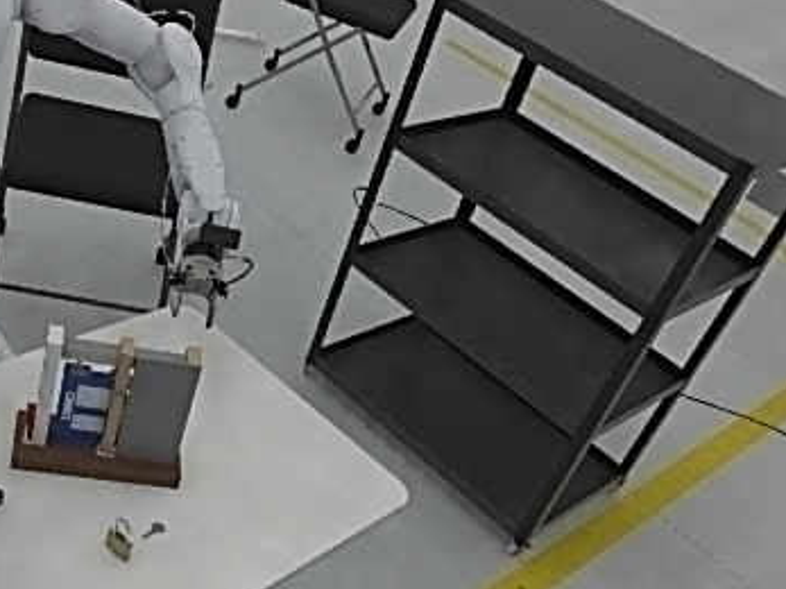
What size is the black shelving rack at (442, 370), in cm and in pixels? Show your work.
Physical size ≈ 114.7 cm
Opposite edges: (398, 439), (664, 33)
Apparent size = √((664 - 398)² + (439 - 33)²) = 485 px
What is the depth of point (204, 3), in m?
2.678
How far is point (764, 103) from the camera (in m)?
2.271
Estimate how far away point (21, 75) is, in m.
2.702
